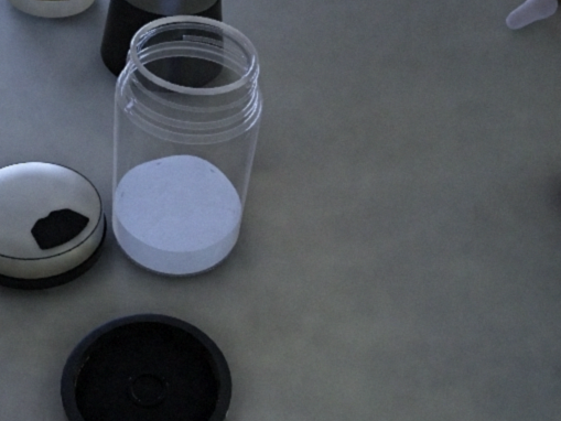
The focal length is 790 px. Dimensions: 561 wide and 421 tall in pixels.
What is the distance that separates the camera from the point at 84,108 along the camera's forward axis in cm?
37.1

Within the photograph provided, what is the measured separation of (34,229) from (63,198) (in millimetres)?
19

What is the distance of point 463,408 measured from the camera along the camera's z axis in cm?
29.2

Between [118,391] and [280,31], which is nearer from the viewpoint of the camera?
[118,391]

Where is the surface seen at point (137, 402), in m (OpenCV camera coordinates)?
(-0.047, 0.063, 0.255)

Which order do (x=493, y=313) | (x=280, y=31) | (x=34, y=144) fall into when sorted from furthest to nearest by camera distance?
(x=280, y=31) → (x=34, y=144) → (x=493, y=313)

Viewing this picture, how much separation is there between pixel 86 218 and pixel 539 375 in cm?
18.6

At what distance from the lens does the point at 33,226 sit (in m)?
0.294

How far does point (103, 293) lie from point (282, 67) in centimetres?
17.5

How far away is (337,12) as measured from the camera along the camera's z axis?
0.467 metres

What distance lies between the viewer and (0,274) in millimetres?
290

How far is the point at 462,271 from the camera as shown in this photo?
34.0 centimetres

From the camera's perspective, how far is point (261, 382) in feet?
0.934

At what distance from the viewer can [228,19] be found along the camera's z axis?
17.44 inches

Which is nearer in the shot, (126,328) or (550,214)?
(126,328)

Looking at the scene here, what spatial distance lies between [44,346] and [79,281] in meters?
0.032

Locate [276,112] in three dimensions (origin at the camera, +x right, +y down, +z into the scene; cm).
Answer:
(-0.2, -4.8, 39.3)
